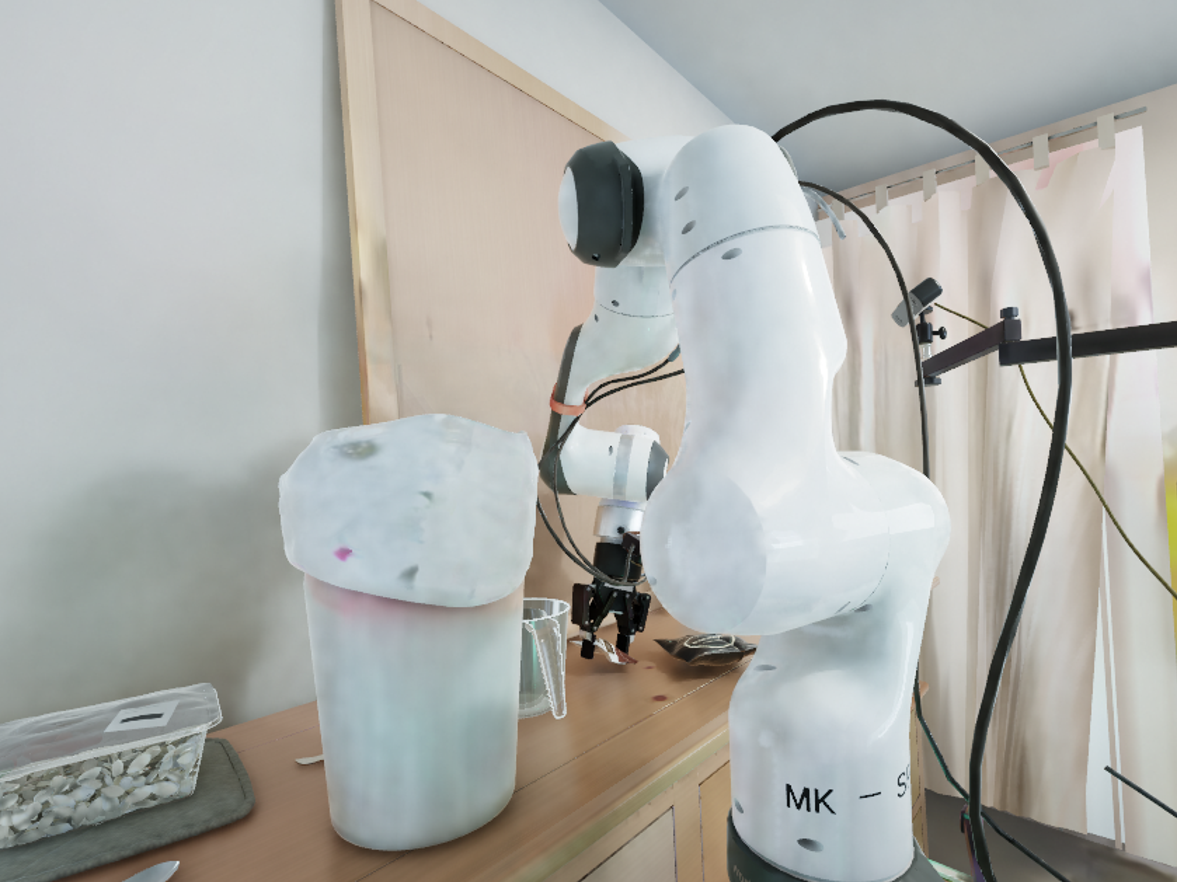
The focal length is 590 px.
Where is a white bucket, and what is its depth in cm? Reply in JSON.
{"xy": [407, 720], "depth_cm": 45.4}
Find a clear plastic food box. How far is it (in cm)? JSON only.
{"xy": [156, 769], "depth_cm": 52.1}
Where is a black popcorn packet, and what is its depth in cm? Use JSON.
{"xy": [703, 651], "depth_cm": 81.4}
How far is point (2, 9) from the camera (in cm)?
61.1
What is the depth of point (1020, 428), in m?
1.896
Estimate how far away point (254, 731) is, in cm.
70.3
